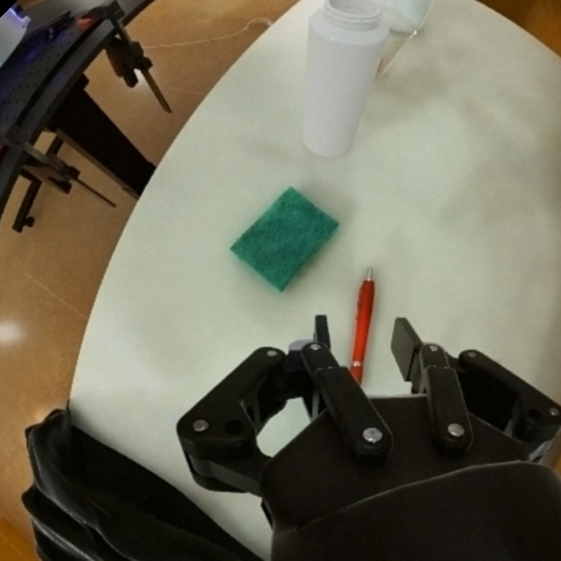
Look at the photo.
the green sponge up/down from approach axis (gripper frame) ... up by 1.9 inches
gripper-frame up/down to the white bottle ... up by 6.4 inches
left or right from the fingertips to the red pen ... right
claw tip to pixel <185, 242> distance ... 7.6 inches
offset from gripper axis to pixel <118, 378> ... left by 9.0 inches / down by 3.4 inches
